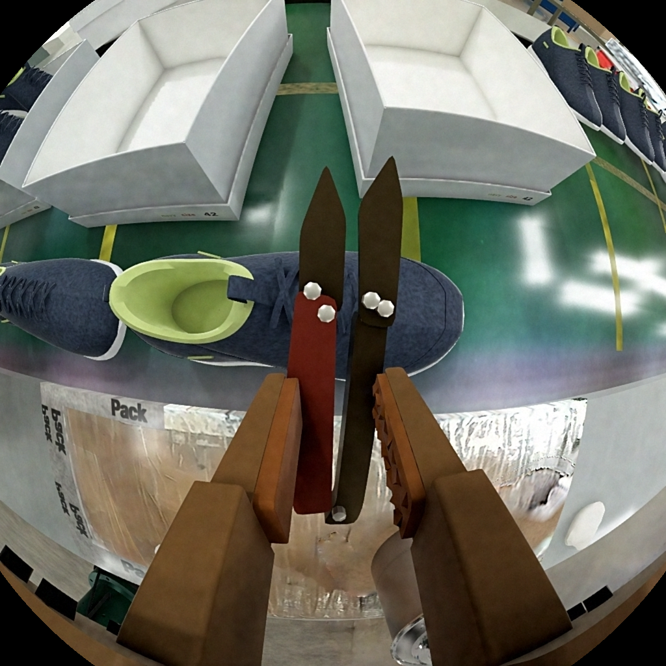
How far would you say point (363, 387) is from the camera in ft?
0.225

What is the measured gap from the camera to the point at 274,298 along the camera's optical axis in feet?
0.460

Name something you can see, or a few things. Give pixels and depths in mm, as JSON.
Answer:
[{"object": "thread snips", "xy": [375, 266], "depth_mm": 64}, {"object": "navy shoe", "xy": [196, 292], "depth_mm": 211}]

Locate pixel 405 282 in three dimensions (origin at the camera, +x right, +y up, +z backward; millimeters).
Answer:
(50, 35, -189)

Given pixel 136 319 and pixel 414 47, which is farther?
pixel 414 47

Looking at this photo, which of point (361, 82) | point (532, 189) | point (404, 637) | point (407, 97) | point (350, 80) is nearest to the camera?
point (404, 637)

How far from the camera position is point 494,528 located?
2.1 cm

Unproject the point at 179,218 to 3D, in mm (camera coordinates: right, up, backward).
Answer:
(-161, 119, -248)

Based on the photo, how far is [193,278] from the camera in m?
0.192

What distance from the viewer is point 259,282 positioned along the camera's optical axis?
5.07 inches

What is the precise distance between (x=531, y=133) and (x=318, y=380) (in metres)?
0.246

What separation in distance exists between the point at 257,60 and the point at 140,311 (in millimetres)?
271

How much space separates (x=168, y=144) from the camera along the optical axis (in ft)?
0.435

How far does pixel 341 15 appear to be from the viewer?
166mm

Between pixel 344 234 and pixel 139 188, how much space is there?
23.4 centimetres

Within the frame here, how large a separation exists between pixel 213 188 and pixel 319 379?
0.207m

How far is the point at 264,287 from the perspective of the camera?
0.434ft

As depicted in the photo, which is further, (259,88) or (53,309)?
(259,88)
